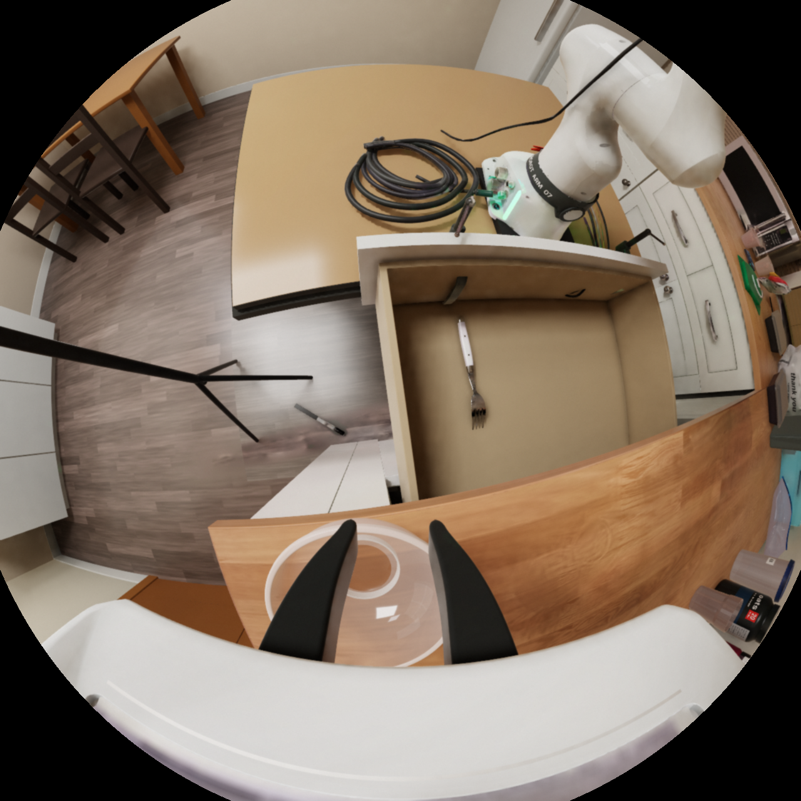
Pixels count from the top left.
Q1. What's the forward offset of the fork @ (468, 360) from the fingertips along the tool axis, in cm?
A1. About 35.8 centimetres along the axis.

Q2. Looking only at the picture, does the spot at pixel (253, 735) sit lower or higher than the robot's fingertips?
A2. In the picture, the spot at pixel (253, 735) appears lower than the robot's fingertips.

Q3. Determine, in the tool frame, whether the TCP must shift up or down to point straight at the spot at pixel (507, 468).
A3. Shift down.

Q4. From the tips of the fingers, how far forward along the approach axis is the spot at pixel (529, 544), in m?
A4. Around 0.135 metres to go.

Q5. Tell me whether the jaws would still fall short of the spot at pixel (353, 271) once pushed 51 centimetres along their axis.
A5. no

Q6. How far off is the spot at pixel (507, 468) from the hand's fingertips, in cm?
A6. Something like 41.6 centimetres.

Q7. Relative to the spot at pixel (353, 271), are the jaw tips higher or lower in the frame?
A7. In the frame, the jaw tips appear lower than the spot at pixel (353, 271).

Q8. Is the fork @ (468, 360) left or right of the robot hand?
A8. The fork @ (468, 360)? right.

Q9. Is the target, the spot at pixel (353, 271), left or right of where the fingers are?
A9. left

